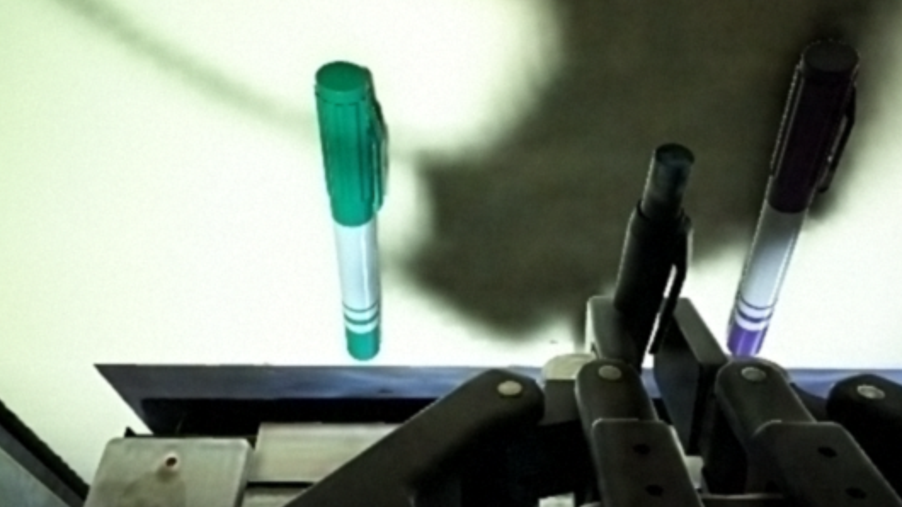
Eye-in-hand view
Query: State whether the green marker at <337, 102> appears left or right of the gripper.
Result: Left
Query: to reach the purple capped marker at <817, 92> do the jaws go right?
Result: Yes
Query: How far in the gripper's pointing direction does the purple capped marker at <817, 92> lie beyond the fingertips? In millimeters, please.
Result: Approximately 48 millimeters
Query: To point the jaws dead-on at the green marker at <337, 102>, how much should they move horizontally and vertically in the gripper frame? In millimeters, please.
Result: Left: 78 millimeters; up: 48 millimeters
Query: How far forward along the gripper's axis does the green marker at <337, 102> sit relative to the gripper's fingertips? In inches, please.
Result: Approximately 1.9 inches
